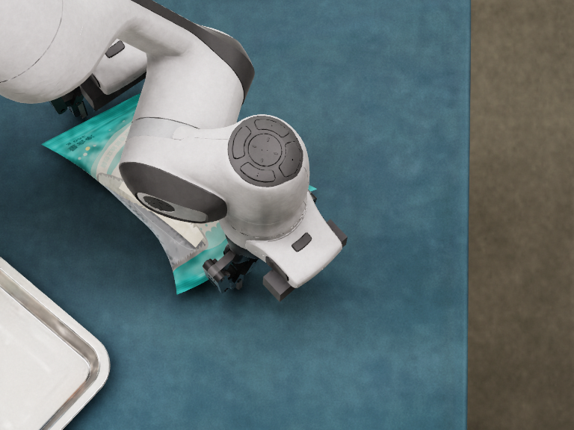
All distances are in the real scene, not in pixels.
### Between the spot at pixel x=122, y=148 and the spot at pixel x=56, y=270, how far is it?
About 0.15 meters

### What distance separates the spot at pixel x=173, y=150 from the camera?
About 2.18 meters

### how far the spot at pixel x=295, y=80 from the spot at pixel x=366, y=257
About 0.22 meters

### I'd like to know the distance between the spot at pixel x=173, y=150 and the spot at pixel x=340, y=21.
About 0.46 meters

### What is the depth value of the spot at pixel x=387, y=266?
About 2.47 meters

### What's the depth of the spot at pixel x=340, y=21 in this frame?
About 2.58 meters

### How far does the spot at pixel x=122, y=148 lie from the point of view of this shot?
About 2.48 meters

